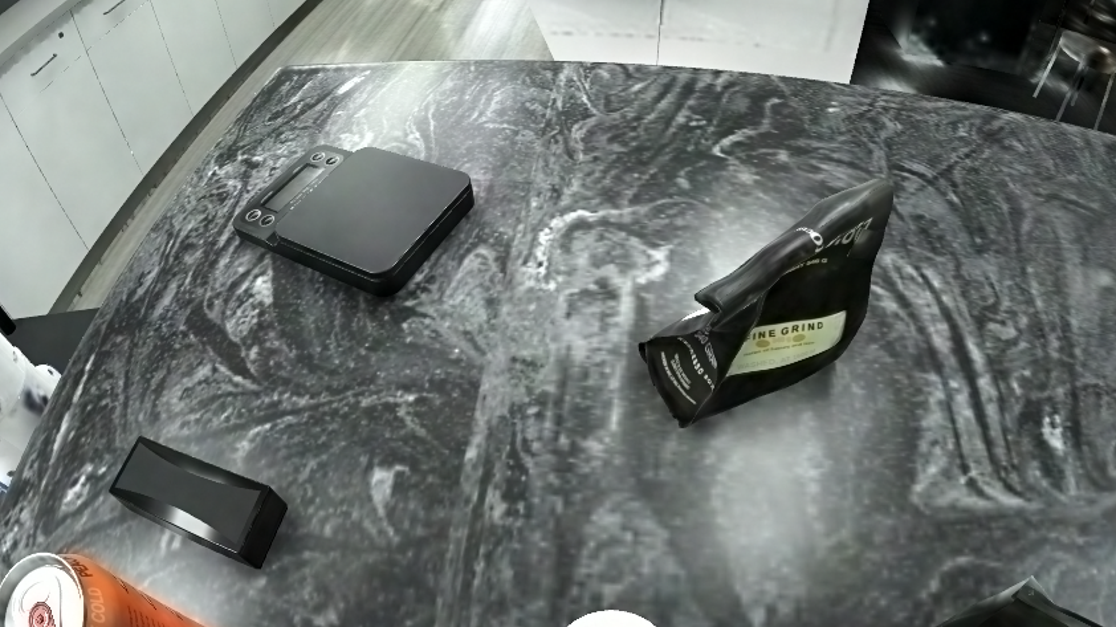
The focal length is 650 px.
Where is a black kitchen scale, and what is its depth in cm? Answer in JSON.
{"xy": [371, 214], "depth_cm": 49.1}
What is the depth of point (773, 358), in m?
0.38
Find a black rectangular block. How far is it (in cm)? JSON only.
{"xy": [176, 481], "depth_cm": 33.1}
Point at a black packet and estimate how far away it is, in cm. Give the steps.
Position in the image: (772, 320)
Opposite edges: (664, 402), (882, 239)
Apparent size = √((882 - 664)² + (402 - 239)²) = 272 px
True size ≈ 16.6 cm
Distance from the camera = focal length × true size / apparent size = 650 × 16.6 / 272 = 39.7 cm
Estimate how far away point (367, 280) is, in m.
0.46
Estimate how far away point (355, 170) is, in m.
0.53
